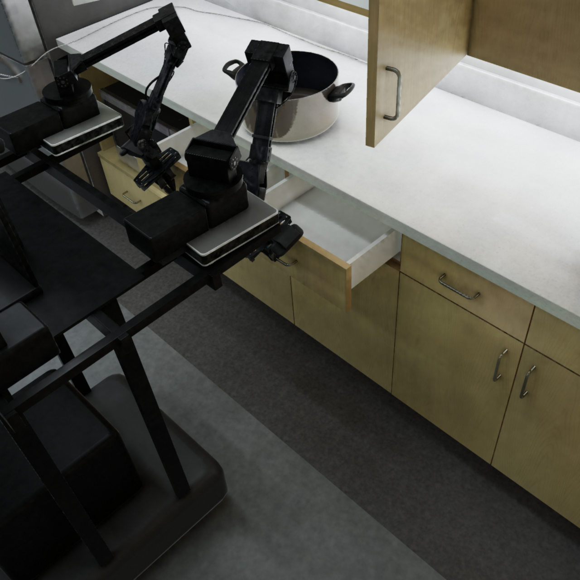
Question: 0.6 meters: is the cabinet door located at column 428, row 28 farther than that from the camera?
Answer: Yes

Question: Of the spot at pixel column 331, row 538 and the spot at pixel column 166, row 9, which has the smaller depth?
Answer: spot at pixel column 166, row 9

Question: camera to the spot at pixel column 122, row 105 distance pls
Measure in meters. No need to be exact. Digits only.
Answer: 2.5

Question: Which of the spot at pixel column 205, row 354 and the spot at pixel column 569, row 48 is at the greater distance from the camera?
Answer: spot at pixel column 205, row 354

Question: Depth to the spot at pixel column 309, row 443, please. Measure in meters. No need to be exact. Digits only.
Answer: 2.2

Question: the depth at the spot at pixel column 290, row 306 in meters? No need to be exact. Digits only.
Answer: 2.4

Question: How far from the cabinet door located at column 428, row 28 is the spot at pixel column 331, row 538 in meters? No need to be exact. Digits only.
Answer: 1.4

